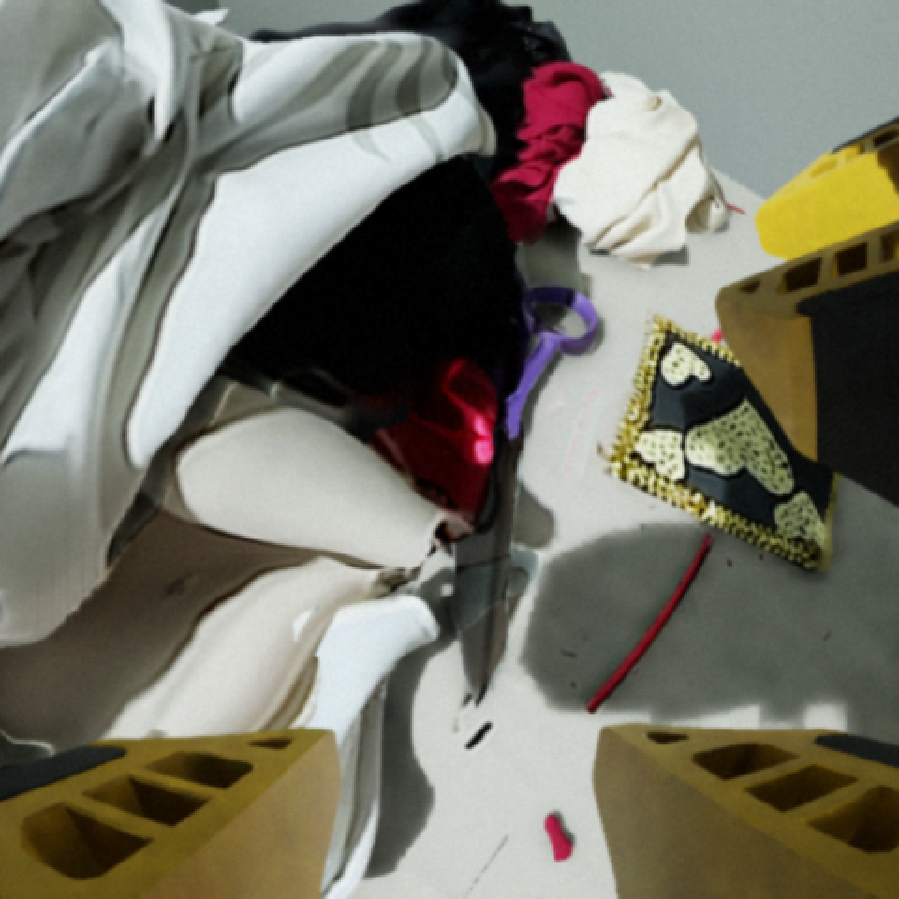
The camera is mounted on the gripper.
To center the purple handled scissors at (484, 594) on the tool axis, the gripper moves 10 mm to the right and 12 mm down.
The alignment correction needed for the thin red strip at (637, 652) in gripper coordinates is 69 mm to the right and 35 mm down.
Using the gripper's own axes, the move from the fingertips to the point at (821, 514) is 173 mm to the right, 9 mm up and 114 mm forward.
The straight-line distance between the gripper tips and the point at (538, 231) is 264 mm.
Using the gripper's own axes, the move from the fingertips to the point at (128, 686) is 98 mm to the left, 24 mm down and 40 mm forward.
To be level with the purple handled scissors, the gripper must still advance 102 mm.
